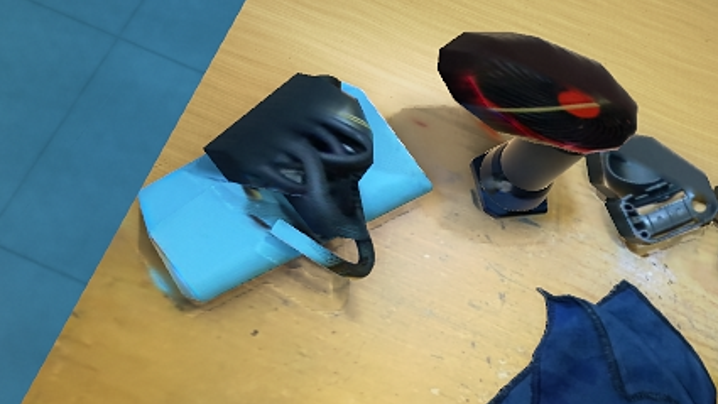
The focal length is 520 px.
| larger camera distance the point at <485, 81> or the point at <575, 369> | The point at <575, 369>. |
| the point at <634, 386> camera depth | 0.328 meters. |
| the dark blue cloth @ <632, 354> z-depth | 0.335 meters. |
